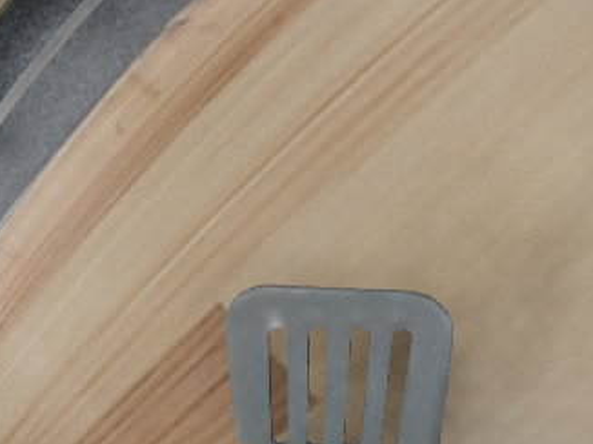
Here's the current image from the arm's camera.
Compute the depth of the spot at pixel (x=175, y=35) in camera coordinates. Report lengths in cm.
11.5 cm from the camera.
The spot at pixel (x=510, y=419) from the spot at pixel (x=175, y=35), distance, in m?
My estimate is 0.108 m.
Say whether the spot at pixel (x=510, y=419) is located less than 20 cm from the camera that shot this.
yes
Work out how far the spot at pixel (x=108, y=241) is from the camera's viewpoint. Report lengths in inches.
Depth: 4.9 in.
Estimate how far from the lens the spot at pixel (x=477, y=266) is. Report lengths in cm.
That's 11.3 cm.
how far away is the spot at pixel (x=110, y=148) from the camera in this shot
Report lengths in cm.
It's roughly 12.1 cm from the lens.
